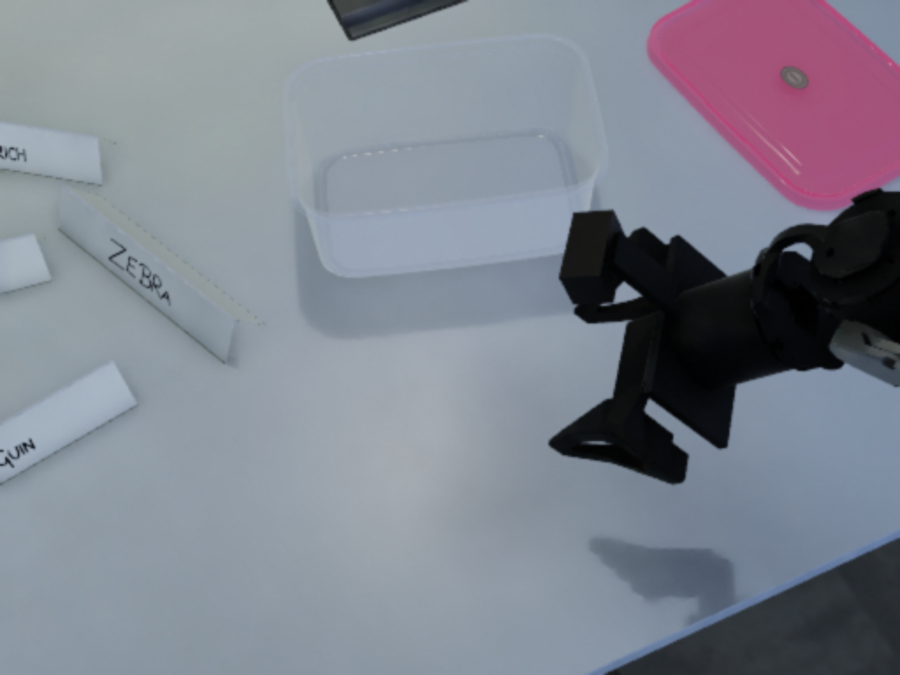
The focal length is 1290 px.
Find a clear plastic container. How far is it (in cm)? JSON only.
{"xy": [540, 130], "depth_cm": 109.2}
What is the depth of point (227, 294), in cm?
102.0
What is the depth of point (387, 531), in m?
0.91
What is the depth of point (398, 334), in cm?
99.5
